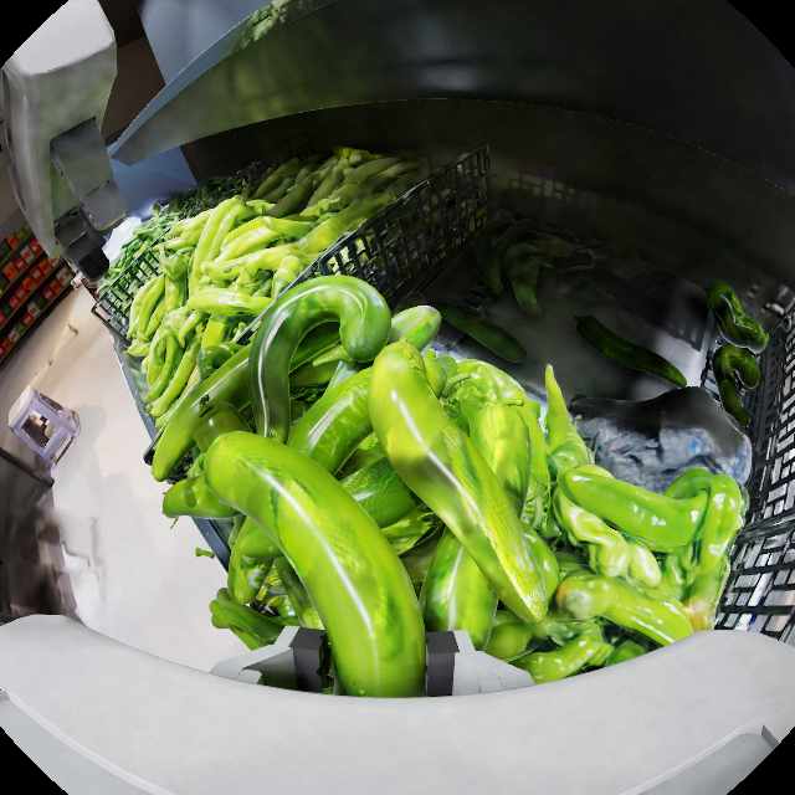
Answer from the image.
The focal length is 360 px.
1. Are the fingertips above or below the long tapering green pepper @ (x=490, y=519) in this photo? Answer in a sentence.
The fingertips appear below the long tapering green pepper @ (x=490, y=519) in the photo.
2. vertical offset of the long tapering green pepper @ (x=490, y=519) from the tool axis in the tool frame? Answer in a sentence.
Seen from the wrist camera, the long tapering green pepper @ (x=490, y=519) sits off the gripper axis vertically, at 4.0 cm up.
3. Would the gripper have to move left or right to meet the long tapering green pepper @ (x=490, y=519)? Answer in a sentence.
Measured against the claw, the long tapering green pepper @ (x=490, y=519) lies right.
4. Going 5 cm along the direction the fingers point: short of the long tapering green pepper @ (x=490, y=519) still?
no
